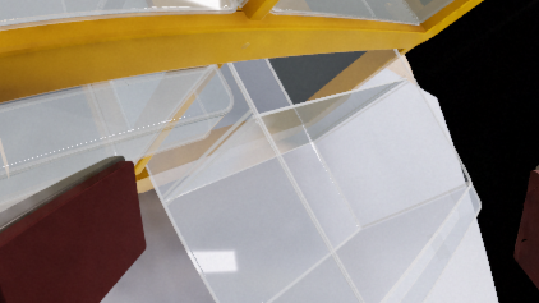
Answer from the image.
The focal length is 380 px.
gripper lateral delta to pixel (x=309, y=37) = 6 mm to the left.
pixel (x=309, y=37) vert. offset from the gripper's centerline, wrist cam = 37 mm up.
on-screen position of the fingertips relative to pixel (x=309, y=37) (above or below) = Below.
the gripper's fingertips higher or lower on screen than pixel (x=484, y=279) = Higher.
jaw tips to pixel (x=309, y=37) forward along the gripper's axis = 46 mm.
